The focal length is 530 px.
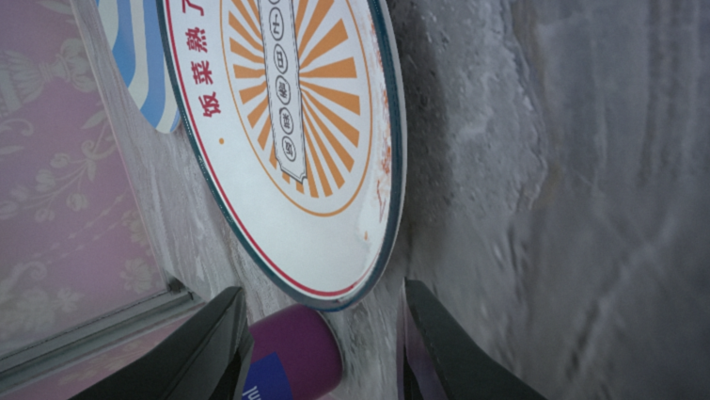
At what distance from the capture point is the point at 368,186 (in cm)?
19.9

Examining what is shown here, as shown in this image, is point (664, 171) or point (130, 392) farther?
point (664, 171)

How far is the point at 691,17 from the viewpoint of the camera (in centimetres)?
10.2

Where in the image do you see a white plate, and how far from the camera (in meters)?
[332, 200], 0.228 meters

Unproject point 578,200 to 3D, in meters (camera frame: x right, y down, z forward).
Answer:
(0.057, 0.000, 0.135)

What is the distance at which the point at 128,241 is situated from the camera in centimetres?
69.2

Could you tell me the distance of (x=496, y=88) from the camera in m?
0.146

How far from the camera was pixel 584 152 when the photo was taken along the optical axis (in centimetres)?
13.0

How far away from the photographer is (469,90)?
15.4cm

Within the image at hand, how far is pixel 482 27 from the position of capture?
14.3cm

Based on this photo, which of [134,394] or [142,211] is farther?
[142,211]

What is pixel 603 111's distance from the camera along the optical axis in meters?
0.122

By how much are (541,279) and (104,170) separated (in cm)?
64.0

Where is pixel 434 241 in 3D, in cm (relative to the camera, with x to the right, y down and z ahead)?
(2.9, 1.5, 19.0)

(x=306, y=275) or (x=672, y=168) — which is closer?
(x=672, y=168)

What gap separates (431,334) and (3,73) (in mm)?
687

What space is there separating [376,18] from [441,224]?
77 mm

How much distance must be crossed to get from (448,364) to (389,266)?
0.482 feet
